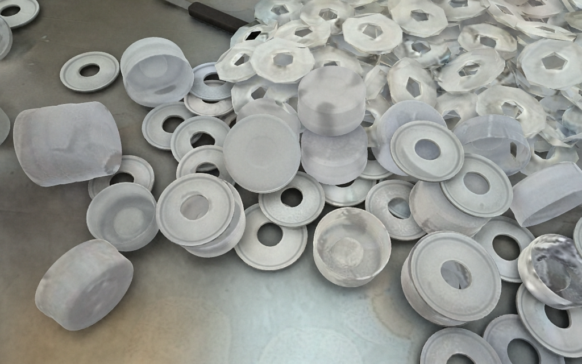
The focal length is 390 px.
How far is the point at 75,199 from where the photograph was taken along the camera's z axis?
30.9cm

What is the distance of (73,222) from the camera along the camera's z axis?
299mm

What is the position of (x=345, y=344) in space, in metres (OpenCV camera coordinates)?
(0.036, 0.109, 0.260)

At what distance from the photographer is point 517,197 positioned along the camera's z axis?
0.288 m

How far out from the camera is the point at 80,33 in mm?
411

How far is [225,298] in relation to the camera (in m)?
0.273

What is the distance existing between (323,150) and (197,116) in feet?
0.392

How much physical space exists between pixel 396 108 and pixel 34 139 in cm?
26.7

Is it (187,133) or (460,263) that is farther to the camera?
(187,133)

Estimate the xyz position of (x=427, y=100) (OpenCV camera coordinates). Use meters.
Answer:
(0.118, -0.070, 0.336)

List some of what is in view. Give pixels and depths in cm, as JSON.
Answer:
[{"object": "white washer", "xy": [216, 190], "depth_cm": 27.8}, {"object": "white cap", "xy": [163, 61], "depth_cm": 34.5}]

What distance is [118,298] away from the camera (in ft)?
0.858

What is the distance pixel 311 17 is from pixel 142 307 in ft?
0.941

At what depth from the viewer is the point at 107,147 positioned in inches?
11.68

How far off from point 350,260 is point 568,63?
242 millimetres

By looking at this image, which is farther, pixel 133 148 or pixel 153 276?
pixel 133 148

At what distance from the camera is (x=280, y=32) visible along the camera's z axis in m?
0.360

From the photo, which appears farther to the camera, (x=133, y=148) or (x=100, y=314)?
(x=133, y=148)
